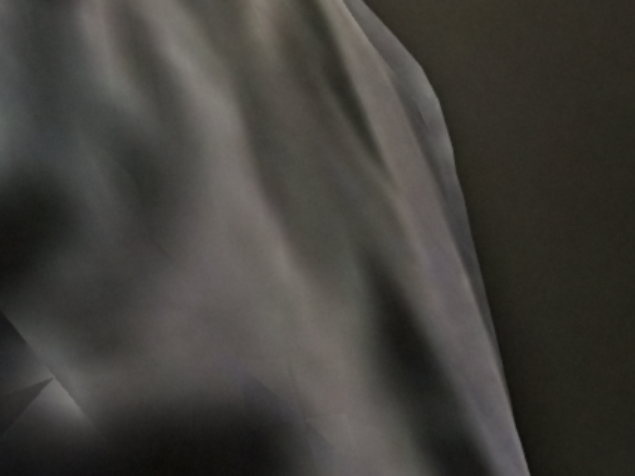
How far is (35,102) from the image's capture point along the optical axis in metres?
0.26

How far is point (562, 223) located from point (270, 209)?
9.1 cm

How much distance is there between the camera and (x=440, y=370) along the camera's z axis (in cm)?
30.3

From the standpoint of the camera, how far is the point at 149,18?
288 mm

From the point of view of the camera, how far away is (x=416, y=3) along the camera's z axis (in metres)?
0.39

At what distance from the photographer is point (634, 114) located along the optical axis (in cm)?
37.9

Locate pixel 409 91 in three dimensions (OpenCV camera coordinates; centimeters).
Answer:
(1.4, -2.3, 38.0)

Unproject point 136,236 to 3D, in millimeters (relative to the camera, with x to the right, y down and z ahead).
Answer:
(-19, 0, 264)

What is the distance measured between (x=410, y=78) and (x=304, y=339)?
0.11m

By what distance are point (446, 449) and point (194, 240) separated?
4.4 centimetres

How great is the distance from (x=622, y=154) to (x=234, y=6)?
0.09 m

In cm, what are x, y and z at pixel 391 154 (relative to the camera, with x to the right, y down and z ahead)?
(1.0, -1.2, 34.1)

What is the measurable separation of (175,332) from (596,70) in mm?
140

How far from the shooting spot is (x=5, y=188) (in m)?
0.25

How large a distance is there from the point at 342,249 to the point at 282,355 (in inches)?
1.06

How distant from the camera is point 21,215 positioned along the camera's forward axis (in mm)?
255

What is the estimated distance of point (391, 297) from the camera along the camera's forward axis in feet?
0.99

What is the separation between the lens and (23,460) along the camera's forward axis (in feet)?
0.85
